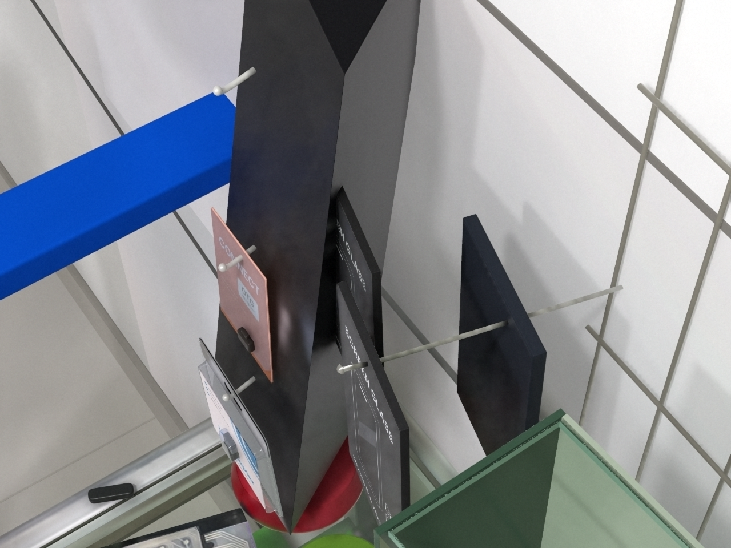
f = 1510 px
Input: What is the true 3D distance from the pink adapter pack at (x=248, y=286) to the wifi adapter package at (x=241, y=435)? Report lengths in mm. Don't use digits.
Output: one hundred thirty-two millimetres
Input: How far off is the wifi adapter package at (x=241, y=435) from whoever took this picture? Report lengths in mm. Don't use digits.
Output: one thousand twenty-four millimetres
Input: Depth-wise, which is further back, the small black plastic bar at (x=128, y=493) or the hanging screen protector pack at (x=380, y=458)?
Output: the small black plastic bar
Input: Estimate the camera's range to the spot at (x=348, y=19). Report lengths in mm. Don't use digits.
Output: seven hundred fifty-two millimetres
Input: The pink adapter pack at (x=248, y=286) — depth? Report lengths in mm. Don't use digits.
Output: nine hundred forty millimetres
